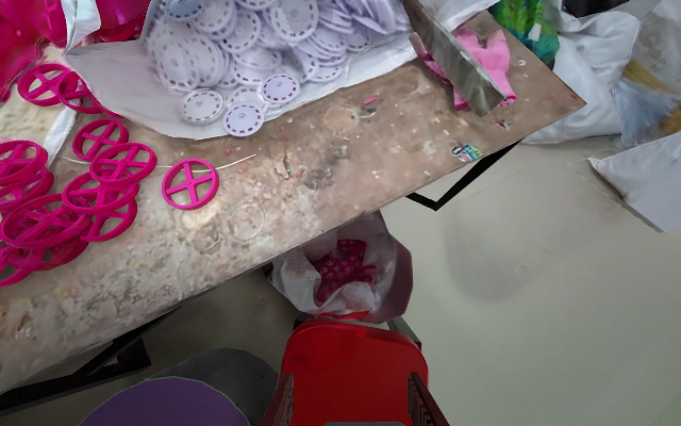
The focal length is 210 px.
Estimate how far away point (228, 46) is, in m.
0.278
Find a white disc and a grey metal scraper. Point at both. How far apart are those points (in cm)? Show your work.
White disc: pixel (233, 120), depth ≈ 26.9 cm
Grey metal scraper: pixel (455, 55), depth ≈ 25.7 cm
Gap across the image ≈ 28.5 cm
Depth gap = 26.9 − 25.7 = 1.2 cm
Total distance = √(gap across the image² + depth gap²) = √(28.5² + 1.2²) = 28.5 cm
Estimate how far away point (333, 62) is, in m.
0.305
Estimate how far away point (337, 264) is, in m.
0.714
